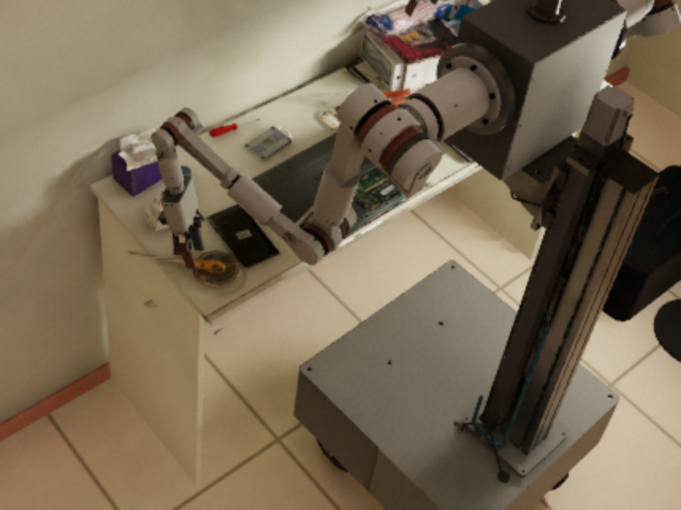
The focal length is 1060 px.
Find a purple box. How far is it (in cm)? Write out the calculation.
Pixel: (146, 176)
Edges: (112, 169), (156, 182)
Span in the image = √((156 − 112)² + (182 − 169)²) = 46 px
Physical span ≈ 10.4 cm
Distance = focal length × physical span ÷ span in the image = 1060 × 10.4 ÷ 46 = 239.7 cm
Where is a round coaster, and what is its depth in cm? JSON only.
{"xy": [216, 255], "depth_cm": 228.5}
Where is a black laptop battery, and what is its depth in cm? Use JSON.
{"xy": [243, 246], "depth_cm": 229.9}
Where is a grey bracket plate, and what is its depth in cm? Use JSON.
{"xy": [262, 152], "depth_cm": 254.1}
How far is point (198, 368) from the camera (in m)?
2.367
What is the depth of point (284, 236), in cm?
202.3
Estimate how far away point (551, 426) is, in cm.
241.0
